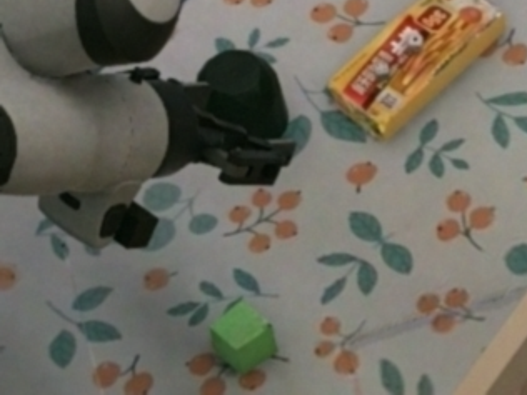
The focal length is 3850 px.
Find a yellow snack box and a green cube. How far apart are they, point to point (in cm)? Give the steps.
Yellow snack box: at (474, 22), depth ≈ 329.4 cm
Green cube: at (244, 352), depth ≈ 308.9 cm
Gap in the image plane ≈ 31.4 cm
Depth gap = 329.4 - 308.9 = 20.5 cm
Straight-line distance = sqrt(gap in the image plane^2 + depth gap^2) = sqrt(31.4^2 + 20.5^2) = 37.5 cm
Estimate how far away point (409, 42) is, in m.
3.273
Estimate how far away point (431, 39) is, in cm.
328.8
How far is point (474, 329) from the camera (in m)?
3.119
